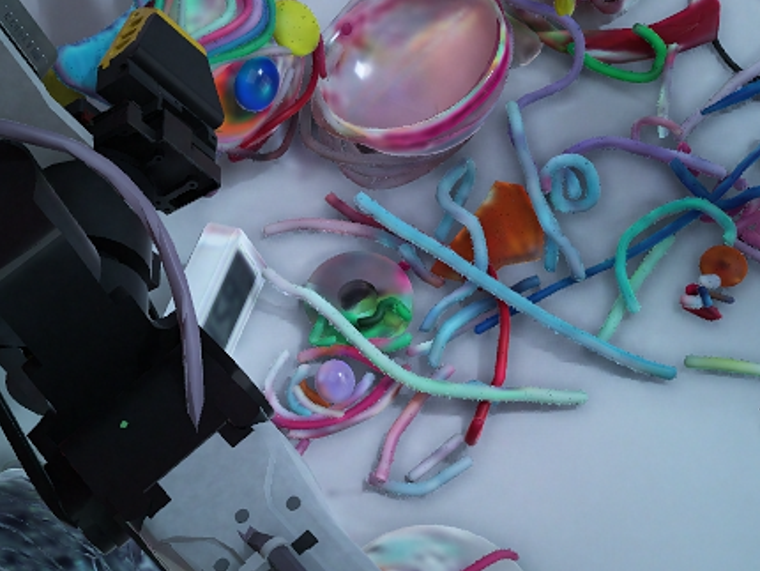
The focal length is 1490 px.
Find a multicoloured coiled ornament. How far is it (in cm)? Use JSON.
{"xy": [338, 375], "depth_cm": 73.5}
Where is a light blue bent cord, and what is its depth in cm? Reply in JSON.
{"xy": [465, 313], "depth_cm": 74.5}
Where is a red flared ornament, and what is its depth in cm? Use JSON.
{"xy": [693, 25], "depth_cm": 79.1}
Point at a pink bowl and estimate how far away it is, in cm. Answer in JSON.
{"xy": [396, 101], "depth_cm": 81.2}
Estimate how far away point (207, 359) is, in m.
0.566
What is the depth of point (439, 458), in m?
0.721
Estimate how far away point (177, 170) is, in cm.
67.0
